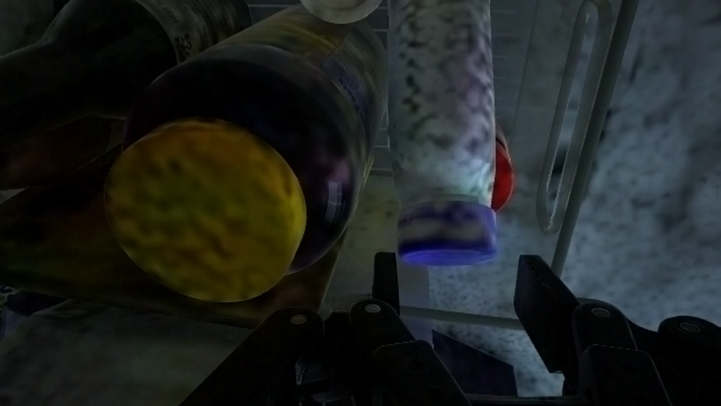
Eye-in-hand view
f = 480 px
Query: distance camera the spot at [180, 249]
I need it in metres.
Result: 0.138 metres.
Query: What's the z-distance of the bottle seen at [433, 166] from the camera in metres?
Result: 0.164 metres.
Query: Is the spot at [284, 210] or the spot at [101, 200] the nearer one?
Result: The spot at [284, 210].
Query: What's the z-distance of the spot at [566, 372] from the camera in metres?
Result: 0.128 metres.
